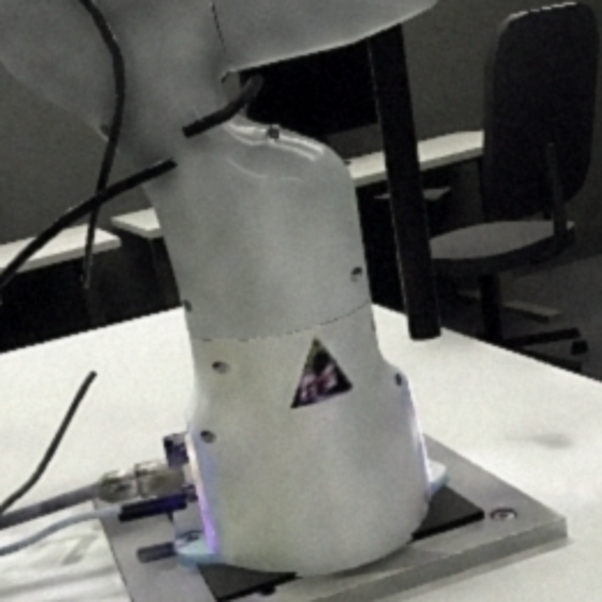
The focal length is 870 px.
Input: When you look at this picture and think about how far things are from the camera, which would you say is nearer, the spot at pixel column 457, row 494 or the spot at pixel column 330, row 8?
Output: The spot at pixel column 330, row 8 is in front.
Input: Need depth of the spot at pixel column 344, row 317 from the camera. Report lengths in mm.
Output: The camera is 486 millimeters from the spot at pixel column 344, row 317.
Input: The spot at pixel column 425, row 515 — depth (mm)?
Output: Maybe 533 millimeters.
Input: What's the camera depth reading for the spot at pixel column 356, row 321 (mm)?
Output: Depth: 493 millimeters.
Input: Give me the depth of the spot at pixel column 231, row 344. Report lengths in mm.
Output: About 478 millimeters.
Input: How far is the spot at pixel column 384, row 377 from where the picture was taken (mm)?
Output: Looks like 521 millimeters.
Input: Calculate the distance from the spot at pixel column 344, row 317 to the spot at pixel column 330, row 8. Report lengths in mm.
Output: About 155 millimeters apart.
